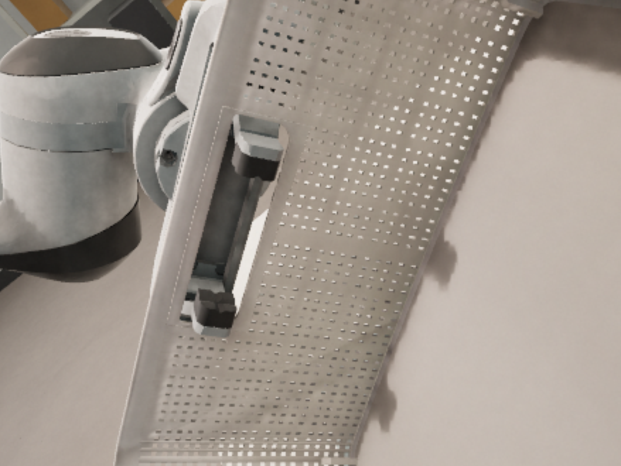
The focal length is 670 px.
1. Find the distance between the gray basket at (x=517, y=369) and the camera. Measure in inches.
I'd estimate 10 inches.
2. Which one's nearer, the surface at (x=14, y=55) or the surface at (x=549, y=410)?
Should be the surface at (x=549, y=410).
3. Depth estimate for the surface at (x=500, y=139), please. Measure in inches.
I'd say 11 inches.
4. How far does the surface at (x=576, y=64) lie from the point of view of this shot in inches?
About 10 inches.
5. The surface at (x=249, y=160) or the surface at (x=174, y=413), which one's closer?
Pretty sure it's the surface at (x=249, y=160).
6. What's the distance from my viewpoint to the surface at (x=246, y=51) in inches?
11 inches, roughly.
7. Next, the distance between the gray basket at (x=517, y=369) and the surface at (x=576, y=64). Measure in inches.
Roughly 5 inches in a straight line.
